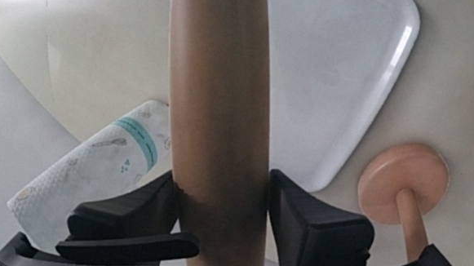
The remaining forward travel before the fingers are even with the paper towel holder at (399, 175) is 2.9 inches.
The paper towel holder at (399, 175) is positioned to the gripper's right.
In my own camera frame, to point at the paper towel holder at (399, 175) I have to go down.
